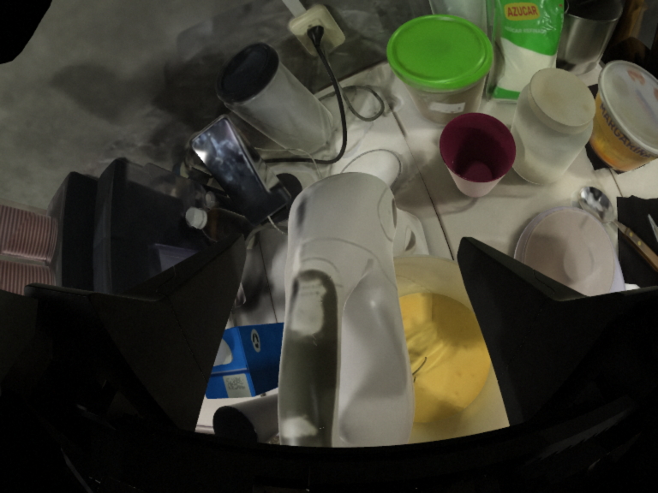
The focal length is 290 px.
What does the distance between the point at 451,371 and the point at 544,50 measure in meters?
0.439

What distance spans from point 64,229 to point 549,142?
60.9 centimetres

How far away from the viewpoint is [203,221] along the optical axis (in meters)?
0.404

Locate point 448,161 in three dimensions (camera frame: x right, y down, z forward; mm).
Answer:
(151, -108, 339)

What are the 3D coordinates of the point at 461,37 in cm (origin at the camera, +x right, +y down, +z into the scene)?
(17.4, -27.5, 28.7)

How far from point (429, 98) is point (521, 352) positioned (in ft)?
1.153

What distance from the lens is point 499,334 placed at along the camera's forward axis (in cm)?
8.1

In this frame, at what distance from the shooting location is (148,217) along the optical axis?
367mm

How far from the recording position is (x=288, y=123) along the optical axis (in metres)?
0.412

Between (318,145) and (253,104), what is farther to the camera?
(318,145)

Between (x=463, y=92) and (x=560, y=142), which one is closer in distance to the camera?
(x=560, y=142)

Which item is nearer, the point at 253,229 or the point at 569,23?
the point at 569,23

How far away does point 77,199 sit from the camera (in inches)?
12.86

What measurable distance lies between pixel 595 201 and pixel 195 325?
0.476 meters

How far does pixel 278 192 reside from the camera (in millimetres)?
446

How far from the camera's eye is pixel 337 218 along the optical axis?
18.6cm

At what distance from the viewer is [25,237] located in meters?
0.282
